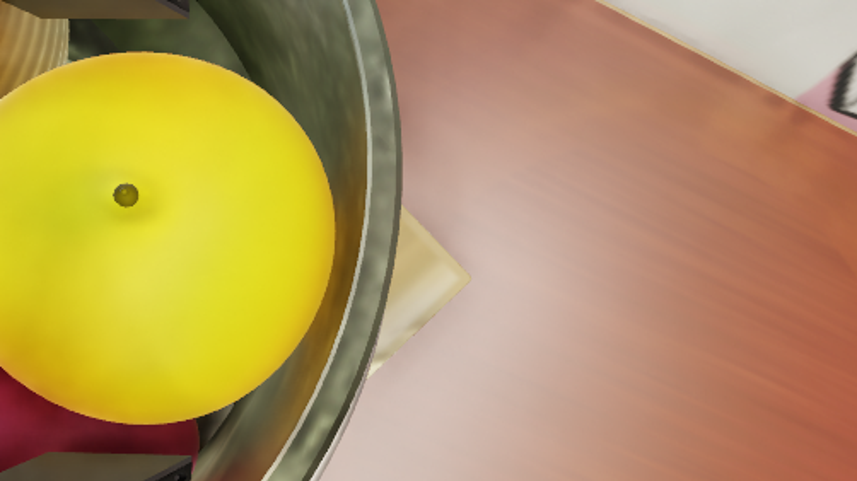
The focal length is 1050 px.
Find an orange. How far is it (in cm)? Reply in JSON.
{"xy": [226, 256], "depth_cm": 19.0}
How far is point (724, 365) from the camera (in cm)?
39.2
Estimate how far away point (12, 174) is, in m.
0.185
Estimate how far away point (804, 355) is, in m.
0.400
